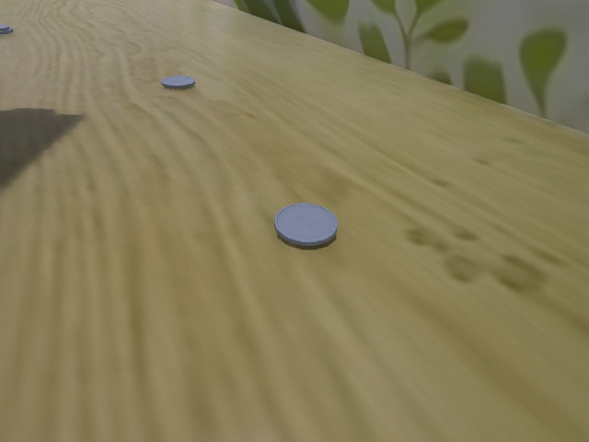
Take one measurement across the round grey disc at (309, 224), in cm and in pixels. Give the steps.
Real span ~ 1.9 cm
Endpoints: (274, 224), (337, 224)
Span in pixels = 337 - 274 = 63 px
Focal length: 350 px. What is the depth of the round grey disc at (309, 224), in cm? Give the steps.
Distance = focal length * real span / span in pixels = 350 * 1.9 / 63 = 10.6 cm
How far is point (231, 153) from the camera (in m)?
0.147
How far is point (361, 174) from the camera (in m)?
0.138
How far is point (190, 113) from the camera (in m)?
0.179
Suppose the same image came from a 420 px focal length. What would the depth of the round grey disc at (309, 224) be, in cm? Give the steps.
Distance = focal length * real span / span in pixels = 420 * 1.9 / 63 = 12.7 cm
